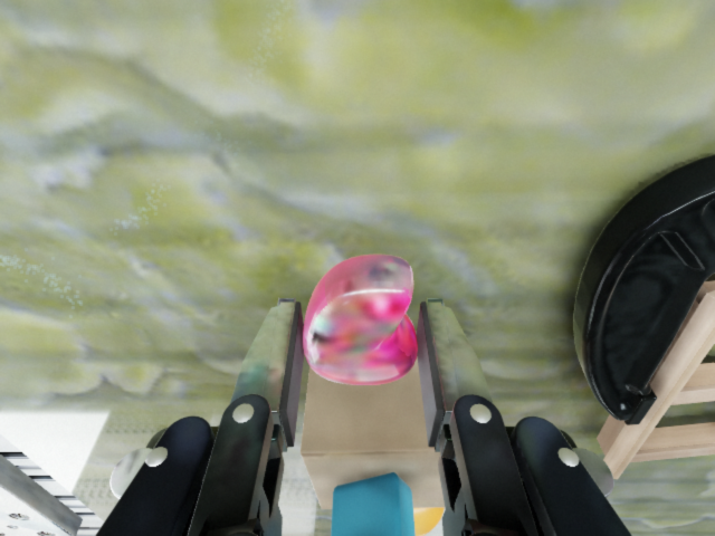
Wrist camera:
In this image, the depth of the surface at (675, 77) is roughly 13.1 cm.
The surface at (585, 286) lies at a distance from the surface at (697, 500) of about 32.0 cm.
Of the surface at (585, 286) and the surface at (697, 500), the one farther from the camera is the surface at (697, 500).
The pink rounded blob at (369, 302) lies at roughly 10.4 cm from the camera.
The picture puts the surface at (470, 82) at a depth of 13.2 cm.
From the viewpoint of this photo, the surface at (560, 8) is 11.9 cm away.
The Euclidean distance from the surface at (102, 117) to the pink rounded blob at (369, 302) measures 10.9 cm.
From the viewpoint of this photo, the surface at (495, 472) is 8.3 cm away.
